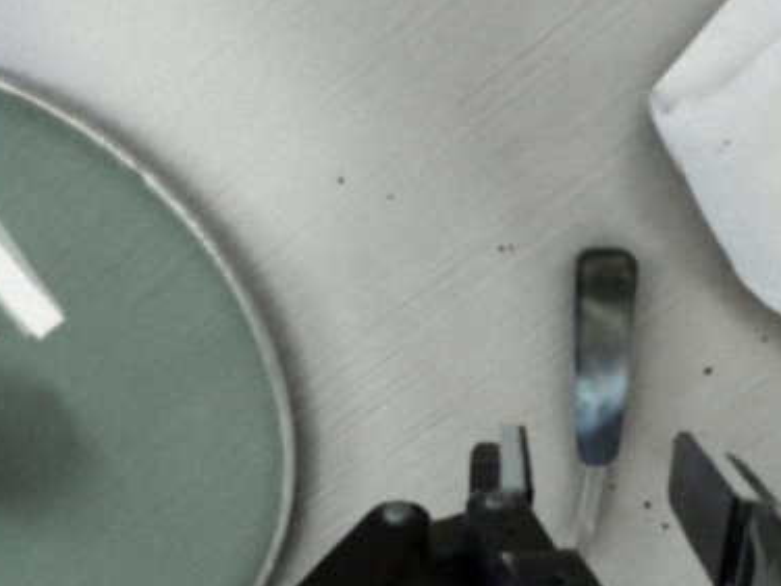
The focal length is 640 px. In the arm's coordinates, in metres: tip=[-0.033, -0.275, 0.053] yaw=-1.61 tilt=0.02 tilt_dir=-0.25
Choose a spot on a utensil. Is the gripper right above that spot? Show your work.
Utensil: at (599, 404)
Where the gripper would land: (566, 378)
Error right in the image ≈ 0.009 m
Error up in the image ≈ -0.003 m
Image right, in the arm's axes = (cos(yaw), sin(yaw)) = (cos(-1.61), sin(-1.61)) = (-0.039, -0.999)
Image up, in the arm's axes = (-sin(yaw), cos(yaw)) = (0.999, -0.039)
Move = error right · image right + error up · image up = 0.009 · (-0.039, -0.999) + (-0.003) · (0.999, -0.039) = (-0.003, -0.009) m
Goal = tip + move = (-0.033, -0.275) + (-0.003, -0.009) = (-0.036, -0.284) m
Length of the move = √((-0.003)² + (-0.009)²) = 0.009 m
Lined up (within 0.02 m)? 0.009 < 0.02, so yes
